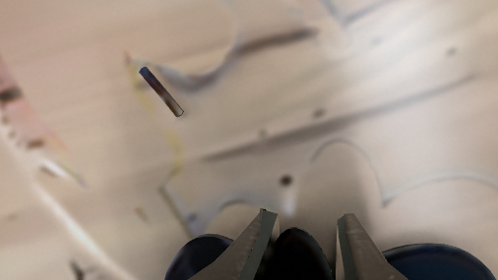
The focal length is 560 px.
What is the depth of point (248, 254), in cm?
11.3
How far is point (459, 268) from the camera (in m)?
0.140
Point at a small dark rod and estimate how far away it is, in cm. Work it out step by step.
Position in the image: (165, 96)
Endpoints: (141, 68), (181, 115)
Span in the image = sqrt((181 - 141)^2 + (115 - 68)^2) = 62 px
Actual span: about 1.7 cm
Depth = focal length * actual span / span in the image = 560 * 1.7 / 62 = 15.4 cm
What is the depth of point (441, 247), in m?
0.141
